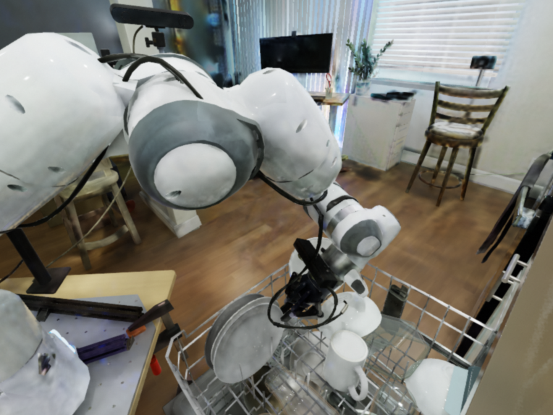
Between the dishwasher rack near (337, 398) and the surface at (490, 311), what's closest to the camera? Comparing the dishwasher rack near (337, 398) with the surface at (490, 311), the nearer to the camera is the dishwasher rack near (337, 398).
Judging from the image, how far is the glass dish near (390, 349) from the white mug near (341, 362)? The distance of the glass dish near (390, 349) from the white mug near (341, 362) is about 10.9 centimeters.
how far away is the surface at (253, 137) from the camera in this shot From where the picture was taken, the surface at (253, 137) is about 25.7 centimeters away.
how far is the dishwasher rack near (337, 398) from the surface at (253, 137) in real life The real-world distance between the surface at (253, 137) and the dishwasher rack near (337, 398) is approximately 62.4 centimeters.
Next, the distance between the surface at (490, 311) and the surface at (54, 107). The Euclidean distance from the surface at (490, 311) to the surface at (54, 107) measures 120.6 centimeters.
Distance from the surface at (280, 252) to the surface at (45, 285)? Straight-line distance, the surface at (45, 285) to the surface at (280, 252): 134.4 centimeters.
